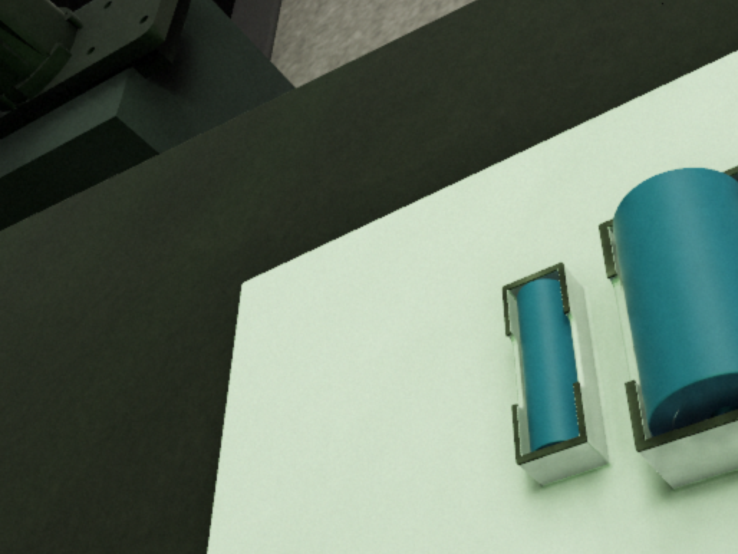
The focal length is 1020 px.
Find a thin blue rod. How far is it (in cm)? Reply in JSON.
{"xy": [540, 382], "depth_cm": 24.5}
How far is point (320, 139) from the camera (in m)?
0.398
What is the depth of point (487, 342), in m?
0.282
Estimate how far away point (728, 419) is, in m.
0.206
